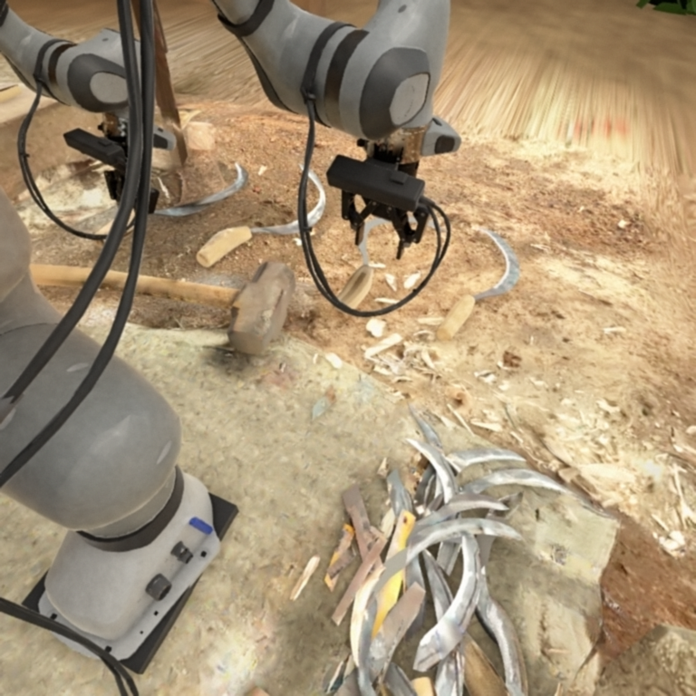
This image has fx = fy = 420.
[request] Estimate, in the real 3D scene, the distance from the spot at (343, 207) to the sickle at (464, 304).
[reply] ~32.6 centimetres
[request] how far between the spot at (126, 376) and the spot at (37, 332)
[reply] ~6.9 centimetres
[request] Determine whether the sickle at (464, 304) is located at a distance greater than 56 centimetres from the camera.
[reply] yes
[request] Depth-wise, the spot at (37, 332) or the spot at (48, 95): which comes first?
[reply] the spot at (37, 332)
